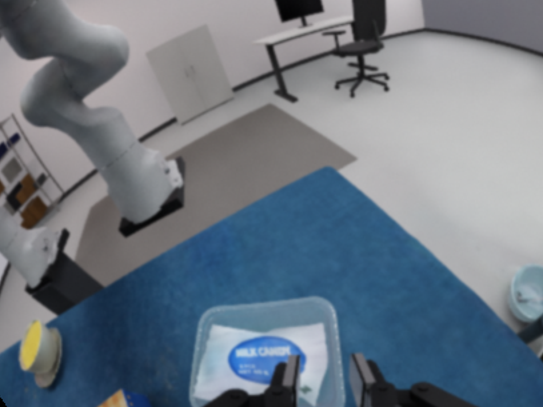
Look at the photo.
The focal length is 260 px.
distance gripper fingertips→pixel (215, 351)? Round it. -> approx. 15 cm
What's the approach distance from the fingertips to pixel (303, 359)? Round it. -> approx. 9 cm
Say whether pixel (303, 359) is left of the gripper. -> yes
If I'm looking through this camera, how far away is pixel (302, 366)? Round it. -> approx. 20 cm
need to line the fingers up with pixel (302, 366), which way, left or right? -> left
